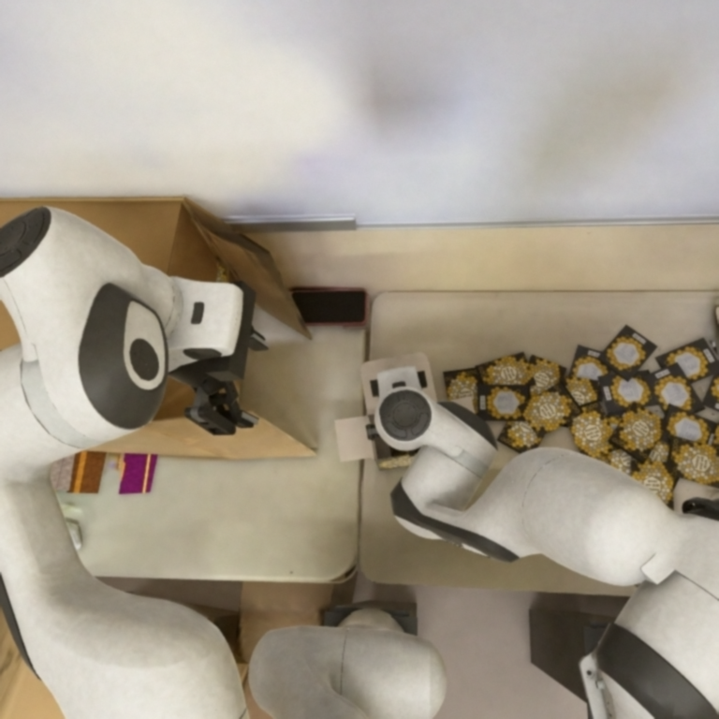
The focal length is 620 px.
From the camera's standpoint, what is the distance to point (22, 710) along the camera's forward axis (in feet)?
3.584

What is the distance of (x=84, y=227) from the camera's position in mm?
471

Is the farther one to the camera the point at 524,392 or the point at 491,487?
the point at 524,392

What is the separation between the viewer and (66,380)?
426 mm

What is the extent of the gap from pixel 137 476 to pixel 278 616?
45.3 centimetres

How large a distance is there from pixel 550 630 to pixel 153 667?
1.301m

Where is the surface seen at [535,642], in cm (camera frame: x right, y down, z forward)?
(47.3, 76.4, 168.1)

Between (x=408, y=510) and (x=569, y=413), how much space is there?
535 mm

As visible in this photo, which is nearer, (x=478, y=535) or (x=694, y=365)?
(x=478, y=535)

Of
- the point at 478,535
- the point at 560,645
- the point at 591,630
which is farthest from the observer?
the point at 560,645

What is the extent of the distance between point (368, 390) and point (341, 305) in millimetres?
246

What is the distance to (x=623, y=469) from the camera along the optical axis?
1.178 meters

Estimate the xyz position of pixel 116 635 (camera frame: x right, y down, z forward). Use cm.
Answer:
(-16.1, 18.3, 41.4)

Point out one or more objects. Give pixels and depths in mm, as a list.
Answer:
- packet [595,435]: 1200 mm

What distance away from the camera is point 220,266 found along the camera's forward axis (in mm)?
1230

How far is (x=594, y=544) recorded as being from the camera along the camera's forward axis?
1.757ft

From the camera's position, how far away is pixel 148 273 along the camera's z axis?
531 millimetres

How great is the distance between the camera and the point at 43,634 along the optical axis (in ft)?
1.406
